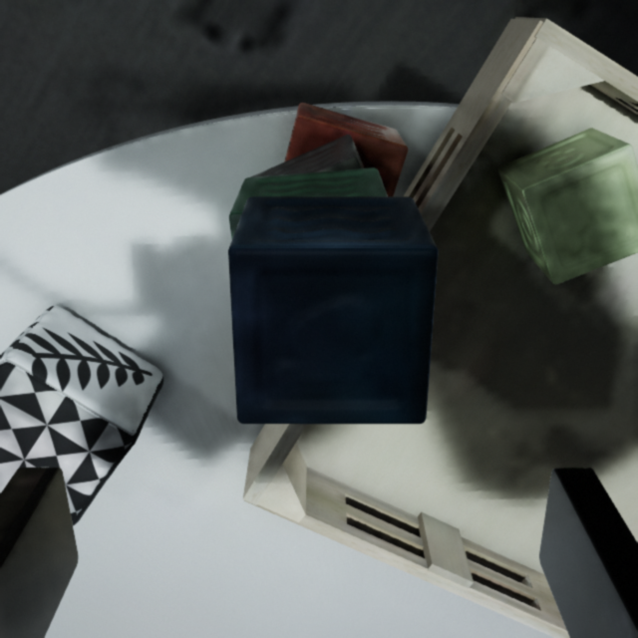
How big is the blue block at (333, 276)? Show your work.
Physical size ≈ 7.1 cm
Opposite edges: (333, 196), (333, 423)
Size in pixels = 423 - 196 = 227 px
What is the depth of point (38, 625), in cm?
11.1
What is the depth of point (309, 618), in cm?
51.5
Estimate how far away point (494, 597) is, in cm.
43.9
